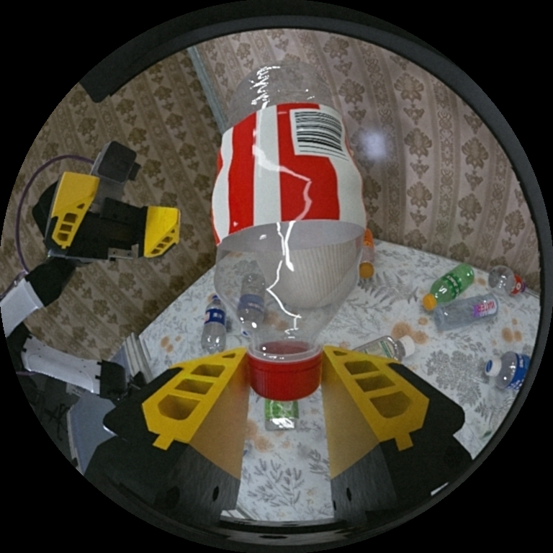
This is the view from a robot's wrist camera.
The distance separating the green plastic bottle @ x=445, y=287 from the fingertips is 37.2 cm.
